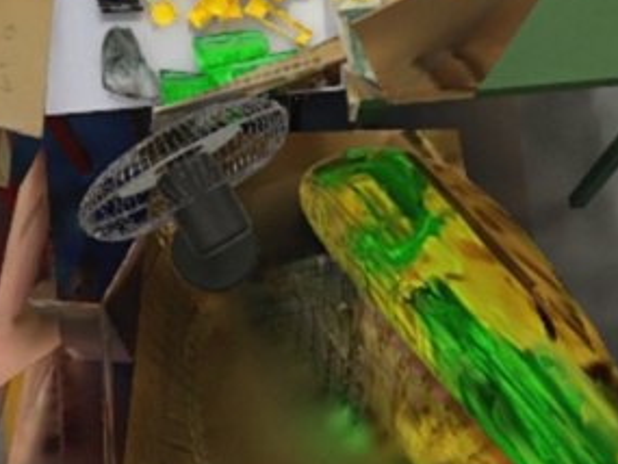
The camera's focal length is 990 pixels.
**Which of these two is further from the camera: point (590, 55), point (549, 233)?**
point (549, 233)

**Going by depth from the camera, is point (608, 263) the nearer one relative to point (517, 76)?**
no

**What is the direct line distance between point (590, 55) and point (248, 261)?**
0.85 m

